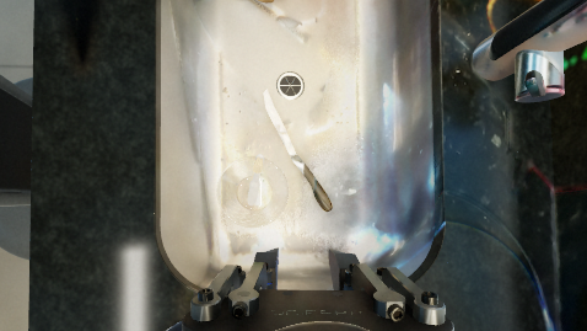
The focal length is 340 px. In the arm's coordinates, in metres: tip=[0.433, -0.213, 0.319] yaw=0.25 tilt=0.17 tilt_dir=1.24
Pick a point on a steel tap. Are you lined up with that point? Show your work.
Steel tap: pixel (542, 52)
Going straight down, the gripper lands at: (276, 222)
Error right in the picture ~ 0.241 m
Error up in the picture ~ 0.182 m
Picture right, in the arm's axes = (cos(yaw), sin(yaw)) = (cos(0.25), sin(0.25)) = (0.969, 0.247)
Picture up, in the arm's axes = (-sin(yaw), cos(yaw)) = (-0.247, 0.969)
Move = error right * picture right + error up * picture up = 0.241 * (0.969, 0.247) + 0.182 * (-0.247, 0.969) = (0.189, 0.236) m
Target = tip + move = (0.433, -0.213) + (0.189, 0.236) = (0.622, 0.023) m
Length of the move = sqrt(0.189**2 + 0.236**2) = 0.302 m
Lined up (within 0.02 m)? 0.302 >= 0.02, so no
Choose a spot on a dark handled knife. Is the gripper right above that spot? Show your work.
Dark handled knife: pixel (318, 190)
Going straight down, the gripper lands at: (276, 222)
Error right in the picture ~ 0.065 m
Error up in the picture ~ 0.052 m
Picture right, in the arm's axes = (cos(yaw), sin(yaw)) = (cos(0.25), sin(0.25)) = (0.969, 0.247)
Picture up, in the arm's axes = (-sin(yaw), cos(yaw)) = (-0.247, 0.969)
Move = error right * picture right + error up * picture up = 0.065 * (0.969, 0.247) + 0.052 * (-0.247, 0.969) = (0.050, 0.066) m
Target = tip + move = (0.433, -0.213) + (0.050, 0.066) = (0.483, -0.147) m
Length of the move = sqrt(0.050**2 + 0.066**2) = 0.083 m
Lined up (within 0.02 m)? 0.083 >= 0.02, so no
